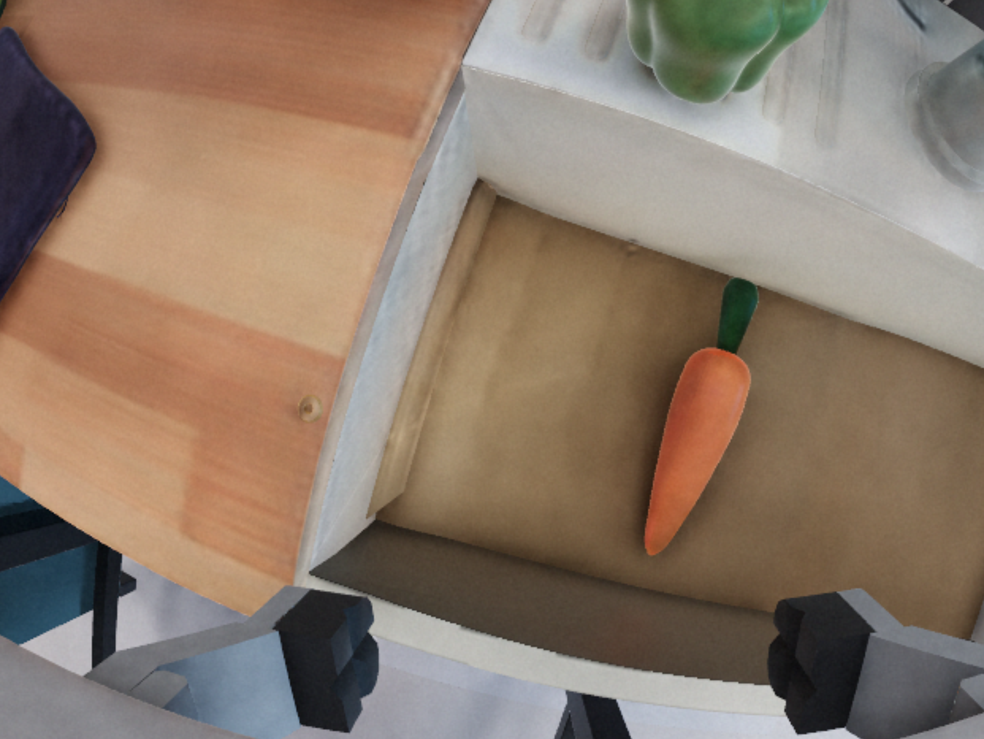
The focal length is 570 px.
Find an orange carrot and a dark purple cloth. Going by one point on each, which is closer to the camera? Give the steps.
Orange carrot: pixel (715, 389), depth ≈ 21.5 cm
Dark purple cloth: pixel (5, 114), depth ≈ 11.5 cm
Compare the depths: 11.5 < 21.5
Answer: dark purple cloth
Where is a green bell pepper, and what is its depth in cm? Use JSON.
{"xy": [732, 19], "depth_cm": 9.8}
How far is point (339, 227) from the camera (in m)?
0.134
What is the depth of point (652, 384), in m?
0.245
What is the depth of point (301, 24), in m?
0.137
